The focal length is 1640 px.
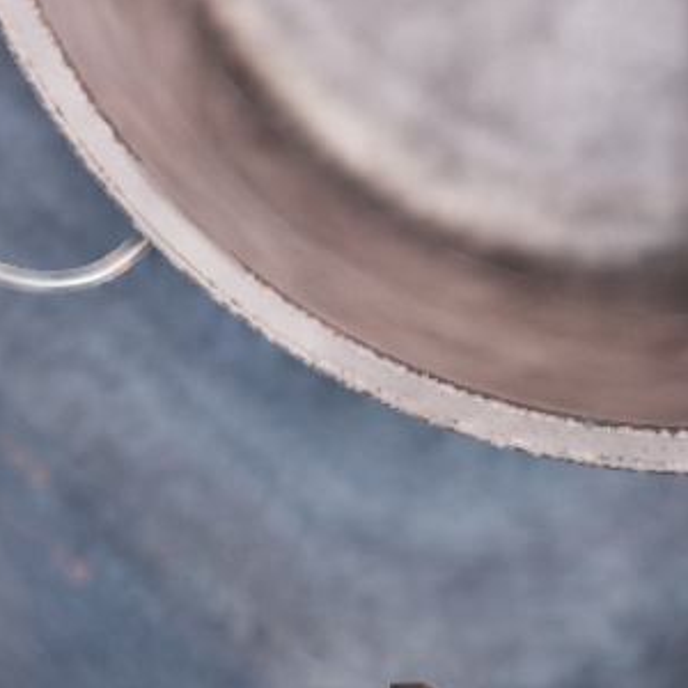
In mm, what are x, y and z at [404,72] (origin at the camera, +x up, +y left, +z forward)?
(62, -14, 386)

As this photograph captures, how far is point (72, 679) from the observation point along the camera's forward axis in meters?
0.342

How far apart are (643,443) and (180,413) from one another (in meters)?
0.125

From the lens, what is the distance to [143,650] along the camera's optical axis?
1.226ft

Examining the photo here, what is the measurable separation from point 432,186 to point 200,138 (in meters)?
0.059

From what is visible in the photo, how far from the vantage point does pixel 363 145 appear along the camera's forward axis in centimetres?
38.6

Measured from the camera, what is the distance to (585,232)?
388mm

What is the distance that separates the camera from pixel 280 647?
15.77 inches

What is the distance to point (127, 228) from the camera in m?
0.399

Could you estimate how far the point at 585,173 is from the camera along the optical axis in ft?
1.275

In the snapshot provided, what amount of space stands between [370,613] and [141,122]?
14.3cm

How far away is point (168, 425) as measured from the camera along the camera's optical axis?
40.5cm

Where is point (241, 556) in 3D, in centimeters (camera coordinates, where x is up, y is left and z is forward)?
(-5.3, 2.5, 40.5)

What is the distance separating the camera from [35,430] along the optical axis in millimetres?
392

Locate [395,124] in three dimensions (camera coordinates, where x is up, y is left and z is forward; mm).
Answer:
(51, -12, 387)
